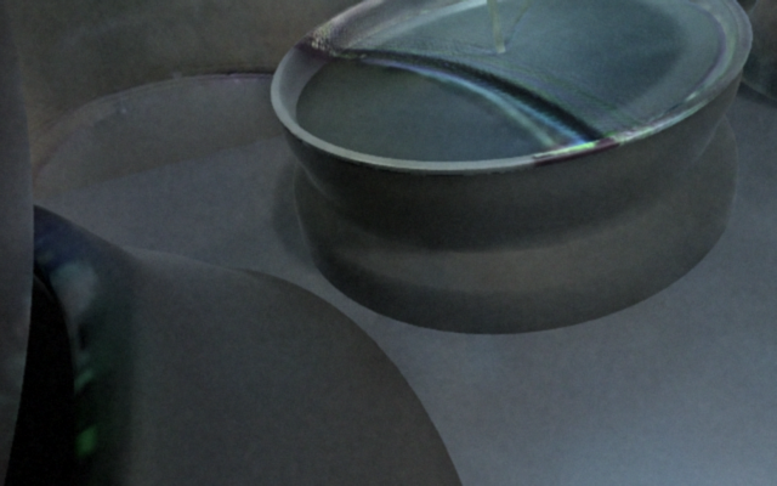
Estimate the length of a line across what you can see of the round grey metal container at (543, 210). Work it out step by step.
Real size ~ 30.5 cm
Opposite edges: (302, 237), (736, 189)
Apparent size = sqrt((736 - 302)**2 + (237 - 189)**2) = 437 px
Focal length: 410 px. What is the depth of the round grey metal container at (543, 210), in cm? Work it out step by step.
Depth = focal length * real size / apparent size = 410 * 30.5 / 437 = 28.6 cm
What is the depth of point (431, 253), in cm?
26.5
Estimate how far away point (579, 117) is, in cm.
23.2
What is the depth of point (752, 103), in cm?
37.5
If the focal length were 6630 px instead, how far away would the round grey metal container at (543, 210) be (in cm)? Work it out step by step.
Depth = focal length * real size / apparent size = 6630 * 30.5 / 437 = 462.7 cm
